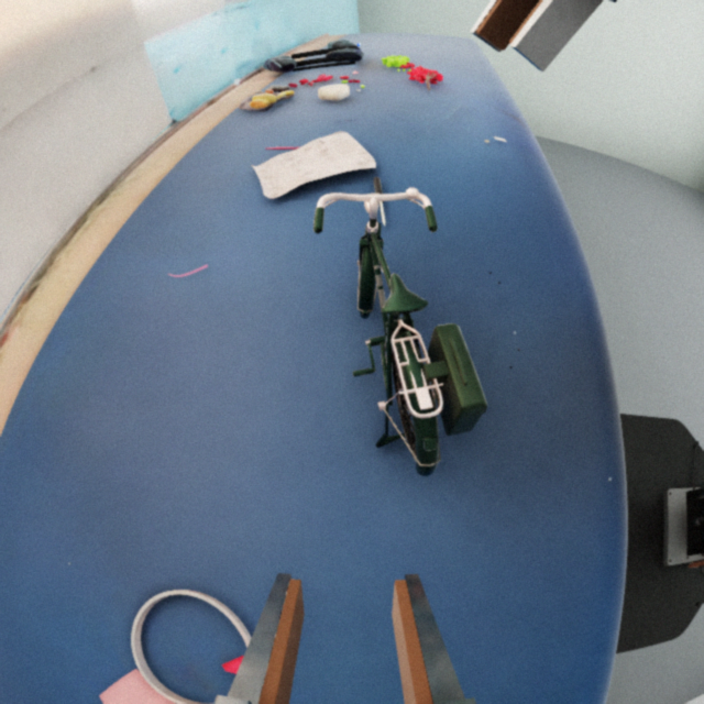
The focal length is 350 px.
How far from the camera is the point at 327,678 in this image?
0.13 metres

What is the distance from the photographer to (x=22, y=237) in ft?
1.00

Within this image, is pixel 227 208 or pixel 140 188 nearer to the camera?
pixel 227 208

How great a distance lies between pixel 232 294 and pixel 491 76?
2.741ft

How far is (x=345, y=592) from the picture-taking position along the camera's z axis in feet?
0.54

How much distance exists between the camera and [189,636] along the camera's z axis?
14.6 cm

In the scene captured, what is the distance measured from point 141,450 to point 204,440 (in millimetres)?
53

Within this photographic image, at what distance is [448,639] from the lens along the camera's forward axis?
0.14 metres

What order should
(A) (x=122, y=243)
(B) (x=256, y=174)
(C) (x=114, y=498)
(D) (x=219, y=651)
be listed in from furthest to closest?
(B) (x=256, y=174) → (A) (x=122, y=243) → (C) (x=114, y=498) → (D) (x=219, y=651)

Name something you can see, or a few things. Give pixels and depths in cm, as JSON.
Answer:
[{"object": "small green model bicycle", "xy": [421, 450], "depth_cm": 14.4}, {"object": "dark green box", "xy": [457, 392], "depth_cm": 13.4}, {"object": "beige-white ring", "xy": [242, 629], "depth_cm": 14.6}, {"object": "off-white sheet", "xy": [298, 167], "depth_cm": 37.4}]

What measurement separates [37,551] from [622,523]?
43.2cm

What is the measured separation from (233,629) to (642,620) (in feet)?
2.55

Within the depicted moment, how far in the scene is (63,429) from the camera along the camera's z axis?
0.23 metres

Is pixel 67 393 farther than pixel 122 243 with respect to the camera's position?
No

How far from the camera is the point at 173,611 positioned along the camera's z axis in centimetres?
15.5

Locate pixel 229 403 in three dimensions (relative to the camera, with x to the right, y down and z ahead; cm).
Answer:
(-8.5, 3.6, 23.3)

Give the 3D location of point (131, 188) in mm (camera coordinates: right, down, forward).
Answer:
(-343, -254, 431)

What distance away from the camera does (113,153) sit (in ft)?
1.39
